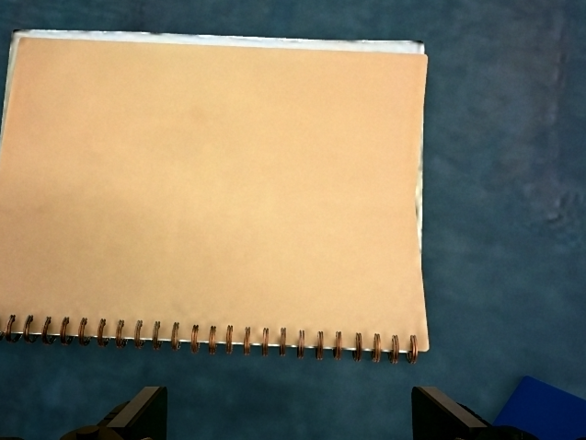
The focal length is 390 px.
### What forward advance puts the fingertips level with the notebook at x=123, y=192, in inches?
Around 1.6in.

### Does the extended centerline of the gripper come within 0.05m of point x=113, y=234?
Nope.

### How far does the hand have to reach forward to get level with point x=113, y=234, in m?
Around 0.040m.

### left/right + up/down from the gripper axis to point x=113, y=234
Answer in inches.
Left 3.2in; up 2.6in.

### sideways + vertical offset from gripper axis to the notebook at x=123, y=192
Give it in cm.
Left 7.8cm; up 8.6cm.

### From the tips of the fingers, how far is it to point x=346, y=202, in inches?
Around 3.7in.

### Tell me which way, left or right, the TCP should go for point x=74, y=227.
Left.

